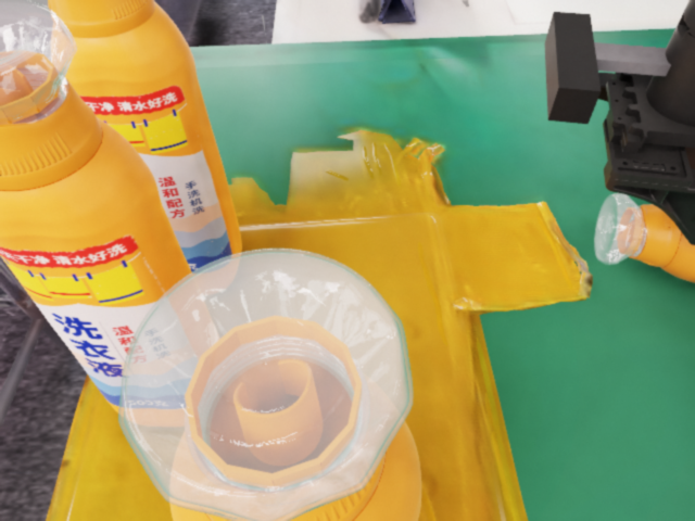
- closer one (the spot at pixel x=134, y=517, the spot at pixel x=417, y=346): The spot at pixel x=134, y=517.
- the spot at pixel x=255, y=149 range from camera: 62.3 centimetres.
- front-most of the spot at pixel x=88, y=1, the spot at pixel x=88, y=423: The spot at pixel x=88, y=1.
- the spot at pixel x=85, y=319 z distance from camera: 29.6 centimetres.
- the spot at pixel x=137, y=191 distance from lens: 26.1 centimetres.
